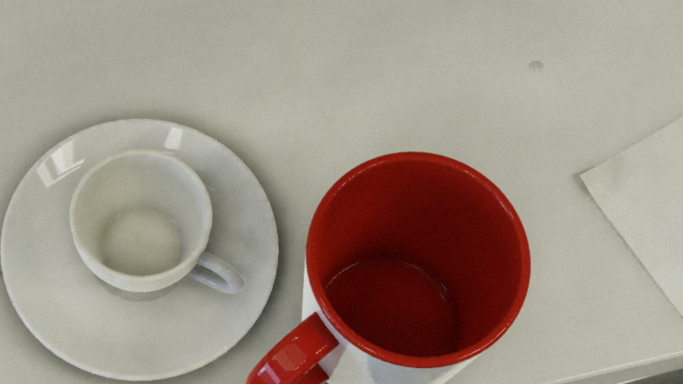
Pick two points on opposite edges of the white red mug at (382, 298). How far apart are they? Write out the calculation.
Real size ≈ 8.2 cm
Opposite edges: (304, 266), (492, 343)
Apparent size = √((492 − 304)² + (343 − 266)²) = 203 px
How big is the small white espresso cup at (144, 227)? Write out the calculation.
Real size ≈ 6.4 cm
Opposite edges: (114, 154), (169, 285)
Apparent size = √((169 − 114)² + (285 − 154)²) = 142 px
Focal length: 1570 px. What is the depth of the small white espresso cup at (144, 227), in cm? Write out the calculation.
Depth = focal length × real size ÷ apparent size = 1570 × 6.4 ÷ 142 = 70.8 cm
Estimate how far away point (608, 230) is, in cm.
77.6
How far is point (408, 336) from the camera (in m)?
0.74
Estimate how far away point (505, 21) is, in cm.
81.0
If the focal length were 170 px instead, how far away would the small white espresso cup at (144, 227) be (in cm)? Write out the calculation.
Depth = focal length × real size ÷ apparent size = 170 × 6.4 ÷ 142 = 7.7 cm
